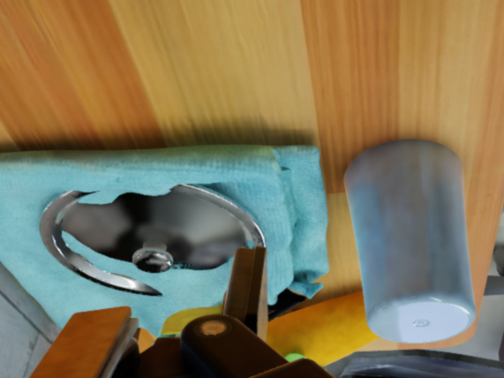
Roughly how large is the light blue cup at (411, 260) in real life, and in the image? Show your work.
Real size ≈ 7.7 cm
Edges: (399, 139), (420, 343)
Apparent size = √((420 − 399)² + (343 − 139)²) = 205 px
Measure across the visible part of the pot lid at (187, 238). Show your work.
Real size ≈ 9.9 cm
Edges: (46, 247), (264, 234)
Apparent size = √((264 − 46)² + (247 − 234)²) = 218 px
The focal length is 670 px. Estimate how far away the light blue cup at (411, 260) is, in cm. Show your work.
Distance from the camera = focal length × real size ÷ apparent size = 670 × 7.7 ÷ 205 = 25.2 cm
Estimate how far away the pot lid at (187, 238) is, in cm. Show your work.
Distance from the camera = focal length × real size ÷ apparent size = 670 × 9.9 ÷ 218 = 30.4 cm
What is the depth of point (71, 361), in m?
0.102
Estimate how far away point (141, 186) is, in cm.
25.4
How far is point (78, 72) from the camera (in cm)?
23.5
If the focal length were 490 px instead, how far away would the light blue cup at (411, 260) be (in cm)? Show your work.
Distance from the camera = focal length × real size ÷ apparent size = 490 × 7.7 ÷ 205 = 18.4 cm
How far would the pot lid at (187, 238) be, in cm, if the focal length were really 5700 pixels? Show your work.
Distance from the camera = focal length × real size ÷ apparent size = 5700 × 9.9 ÷ 218 = 258.9 cm
